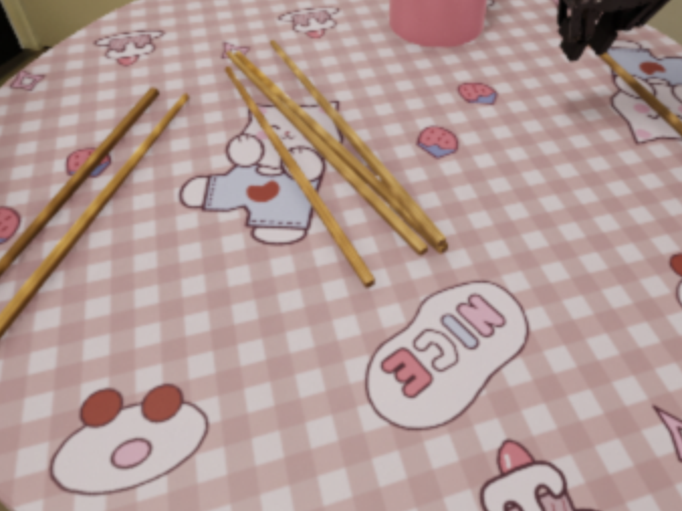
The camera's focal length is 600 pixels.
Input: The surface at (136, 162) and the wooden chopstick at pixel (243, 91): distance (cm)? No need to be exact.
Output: 10 cm
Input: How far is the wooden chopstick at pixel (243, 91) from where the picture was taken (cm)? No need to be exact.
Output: 45 cm
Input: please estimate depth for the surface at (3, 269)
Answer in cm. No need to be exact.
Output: 35 cm
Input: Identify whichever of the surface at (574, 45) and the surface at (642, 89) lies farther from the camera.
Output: the surface at (642, 89)
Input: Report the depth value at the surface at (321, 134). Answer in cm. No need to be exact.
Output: 41 cm
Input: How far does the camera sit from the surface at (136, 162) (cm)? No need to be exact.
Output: 41 cm
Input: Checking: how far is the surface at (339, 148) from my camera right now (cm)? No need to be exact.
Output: 40 cm
